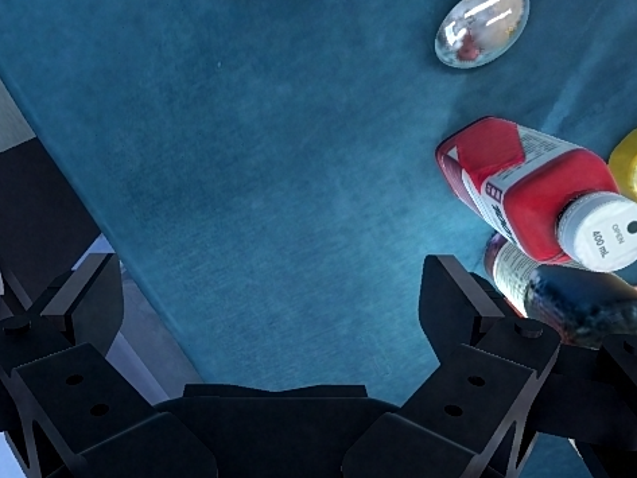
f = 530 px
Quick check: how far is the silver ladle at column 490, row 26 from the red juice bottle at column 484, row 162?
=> Around 4 inches, point to point.
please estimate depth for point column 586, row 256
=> Around 11 inches.
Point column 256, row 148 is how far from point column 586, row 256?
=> I get 10 inches.
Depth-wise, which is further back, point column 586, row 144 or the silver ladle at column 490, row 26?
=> I'd go with point column 586, row 144.
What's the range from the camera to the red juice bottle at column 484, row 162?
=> I'd say 14 inches.
